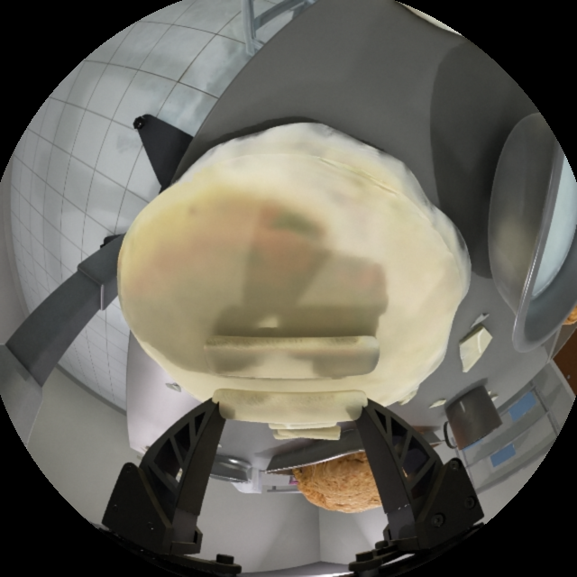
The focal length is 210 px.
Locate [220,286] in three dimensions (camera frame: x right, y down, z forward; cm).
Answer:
(-2.7, -0.1, 8.2)

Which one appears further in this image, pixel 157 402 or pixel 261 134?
pixel 157 402

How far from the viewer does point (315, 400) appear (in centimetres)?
9.3

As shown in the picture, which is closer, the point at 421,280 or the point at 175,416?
the point at 421,280

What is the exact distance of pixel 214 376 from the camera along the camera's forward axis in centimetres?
11.9

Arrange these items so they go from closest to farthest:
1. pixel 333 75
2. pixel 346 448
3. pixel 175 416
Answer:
pixel 333 75, pixel 346 448, pixel 175 416

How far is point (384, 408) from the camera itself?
87 millimetres

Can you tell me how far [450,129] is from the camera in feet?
0.225

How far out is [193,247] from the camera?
74 millimetres

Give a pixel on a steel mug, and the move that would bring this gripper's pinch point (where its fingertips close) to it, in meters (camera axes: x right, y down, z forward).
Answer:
[474,406], offset (0.304, 0.132, 0.108)

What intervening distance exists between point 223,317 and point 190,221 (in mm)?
44

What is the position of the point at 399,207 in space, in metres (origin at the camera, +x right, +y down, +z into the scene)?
(0.042, -0.030, 0.068)

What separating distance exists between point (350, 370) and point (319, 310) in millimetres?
31

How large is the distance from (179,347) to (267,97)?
5.34 inches

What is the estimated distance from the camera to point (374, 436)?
0.075 meters

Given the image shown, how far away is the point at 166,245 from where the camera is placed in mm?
74

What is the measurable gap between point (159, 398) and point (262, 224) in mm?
287

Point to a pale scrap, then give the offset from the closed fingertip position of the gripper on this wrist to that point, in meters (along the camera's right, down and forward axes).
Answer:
(480,335), offset (0.194, -0.013, 0.044)

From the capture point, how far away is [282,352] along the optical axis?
0.086m

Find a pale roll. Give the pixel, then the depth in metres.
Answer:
[285,403], 0.093 metres
